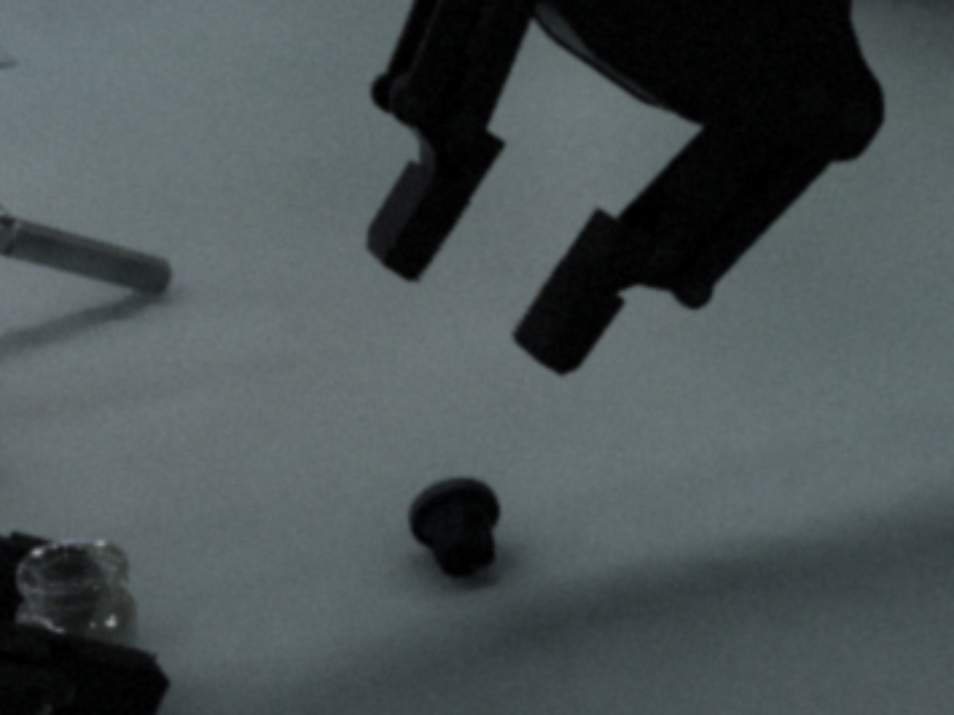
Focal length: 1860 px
### Grasp planning: width of the black rubber stopper, in inches? Return JSON.
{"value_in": 0.7}

### please estimate depth for the black rubber stopper
[inches] Return JSON.
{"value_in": 14.7}

